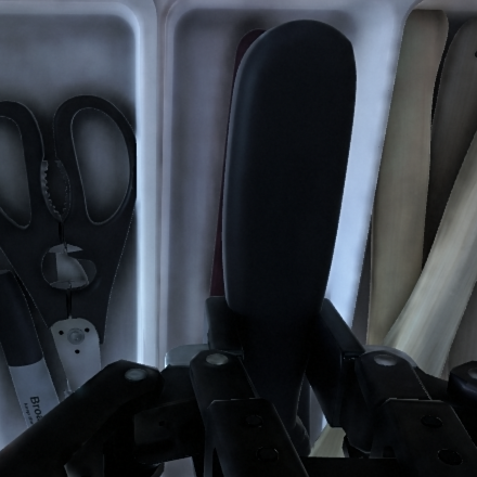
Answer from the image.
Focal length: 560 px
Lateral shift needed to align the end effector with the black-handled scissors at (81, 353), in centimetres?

left: 7.5 cm

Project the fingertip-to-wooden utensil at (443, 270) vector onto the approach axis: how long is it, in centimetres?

about 9.2 cm

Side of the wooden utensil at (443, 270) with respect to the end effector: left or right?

right

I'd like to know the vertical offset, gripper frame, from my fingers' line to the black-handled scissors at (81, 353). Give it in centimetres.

down: 7.2 cm

